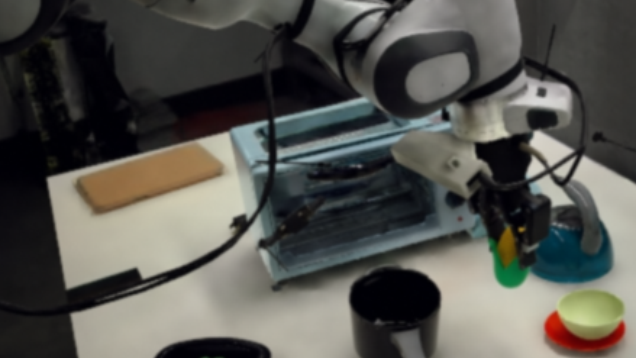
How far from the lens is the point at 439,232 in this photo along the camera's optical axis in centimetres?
130.6

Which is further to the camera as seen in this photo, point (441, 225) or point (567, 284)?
point (441, 225)

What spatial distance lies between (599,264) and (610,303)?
114 millimetres

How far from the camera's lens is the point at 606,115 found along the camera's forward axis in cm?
216.1

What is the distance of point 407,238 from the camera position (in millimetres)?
1295

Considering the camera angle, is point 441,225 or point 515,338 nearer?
point 515,338

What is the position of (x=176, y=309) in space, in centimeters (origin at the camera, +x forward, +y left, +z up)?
(129.4, 20.7, -19.0)

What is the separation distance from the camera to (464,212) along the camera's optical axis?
1304mm

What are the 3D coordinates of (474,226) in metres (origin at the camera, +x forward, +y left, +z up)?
(1.332, -0.239, -0.073)

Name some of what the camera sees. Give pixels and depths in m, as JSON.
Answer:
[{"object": "teal kettle", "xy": [559, 258], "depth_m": 1.187}, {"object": "brown cutting board", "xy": [190, 163], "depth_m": 1.773}, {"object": "pale bowl", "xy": [587, 309], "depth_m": 1.098}, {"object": "black pot", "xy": [377, 302], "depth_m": 1.140}]

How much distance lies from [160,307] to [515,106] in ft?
2.136

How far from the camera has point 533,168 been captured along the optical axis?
1544 mm

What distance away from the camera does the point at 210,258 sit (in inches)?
33.81

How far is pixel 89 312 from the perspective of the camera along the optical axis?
1.324 metres

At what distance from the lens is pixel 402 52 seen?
2.739ft

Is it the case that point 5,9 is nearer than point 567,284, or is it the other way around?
point 5,9

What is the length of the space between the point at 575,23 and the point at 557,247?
1093 mm

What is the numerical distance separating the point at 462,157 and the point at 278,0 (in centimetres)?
24.3
